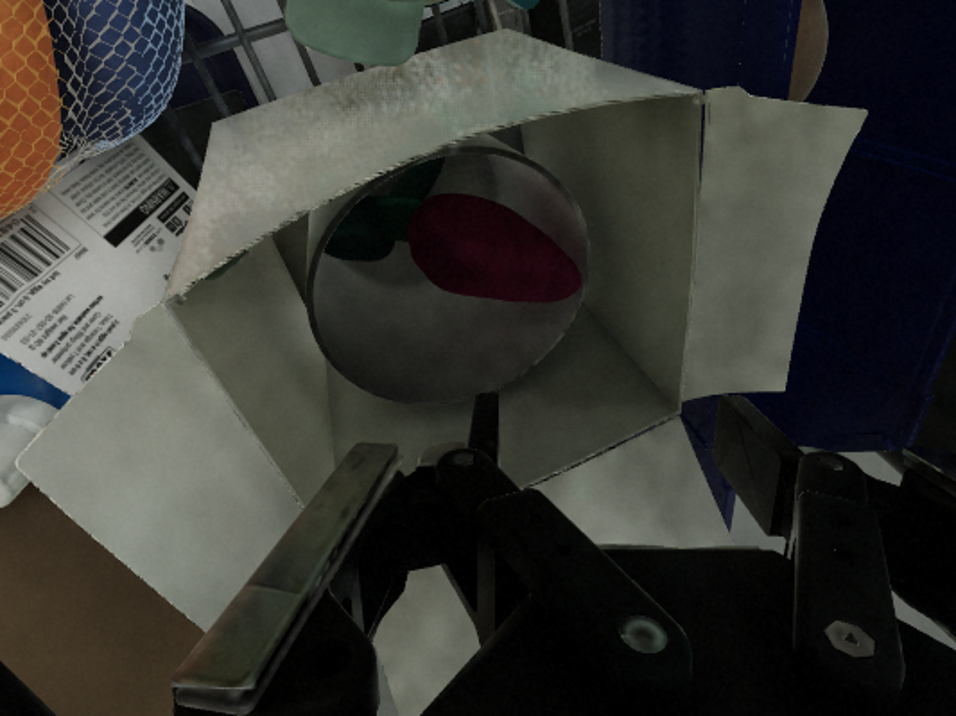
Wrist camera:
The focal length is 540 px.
How far is the fingertip position from the pink plush radish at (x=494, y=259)?
a: 7.2 cm
b: 14.4 cm
a
Up or down relative to the camera picture to get the arm pointing at the surface at (x=560, y=427)?
a: up
b: down
b
Quick sanity check: is the surface at (x=709, y=178) closer than 5 cm to the end effector tips?
a: No
b: Yes
a
How far ahead of the fingertips is the surface at (x=560, y=427), measured along the gripper's pointing direction?
a: 7.7 cm
b: 4.5 cm
c: 1.5 cm
d: 2.6 cm
b
how far is the surface at (x=560, y=427) off the gripper centerline, left or right, in cm?
0.8 cm to the left
